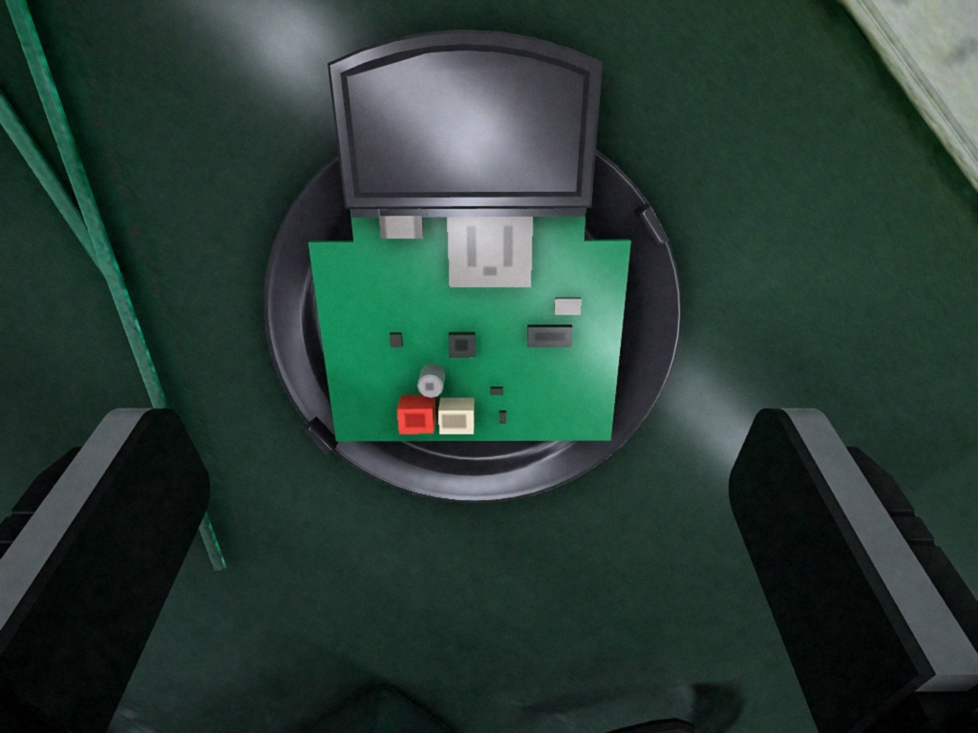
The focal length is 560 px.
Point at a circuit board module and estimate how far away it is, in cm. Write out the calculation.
Position in the image: (454, 376)
Edges: (472, 29), (472, 502)
Size in pixels = 502 − 29 = 473 px
Real size ≈ 10.0 cm
Depth = focal length × real size ÷ size in pixels = 560 × 10.0 ÷ 473 = 11.8 cm
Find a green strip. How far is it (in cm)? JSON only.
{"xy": [97, 238], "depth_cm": 11.4}
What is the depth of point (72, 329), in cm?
12.7
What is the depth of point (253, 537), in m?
0.153
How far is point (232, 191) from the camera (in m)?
0.115
